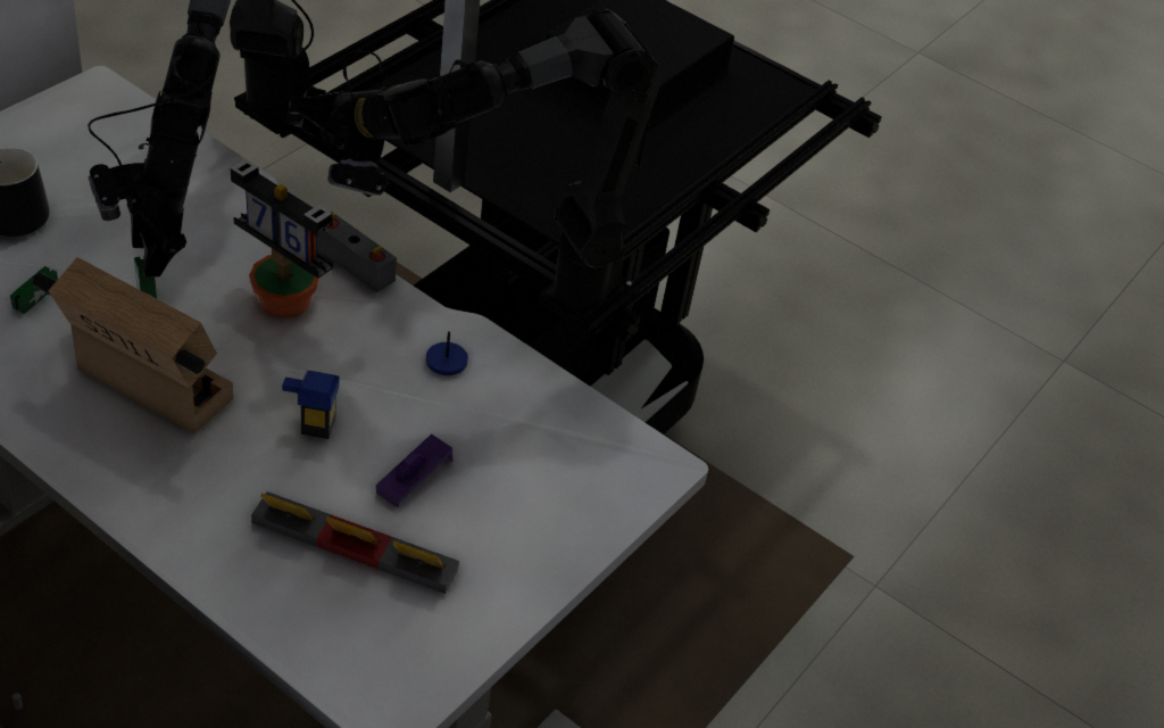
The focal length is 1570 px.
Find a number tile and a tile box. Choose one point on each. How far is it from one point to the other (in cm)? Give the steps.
Number tile: pixel (255, 212), depth ≈ 205.4 cm
Tile box: pixel (108, 334), depth ≈ 189.7 cm
Difference in the image plane ≈ 21.8 cm
Depth difference = 205.4 - 189.7 = 15.7 cm
Straight-line distance = √(difference in the image plane² + depth difference²) = √(21.8² + 15.7²) = 26.9 cm
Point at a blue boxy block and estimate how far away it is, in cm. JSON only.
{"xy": [319, 393], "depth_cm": 192.1}
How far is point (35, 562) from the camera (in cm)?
263.4
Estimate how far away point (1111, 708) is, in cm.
268.8
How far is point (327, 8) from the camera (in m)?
3.906
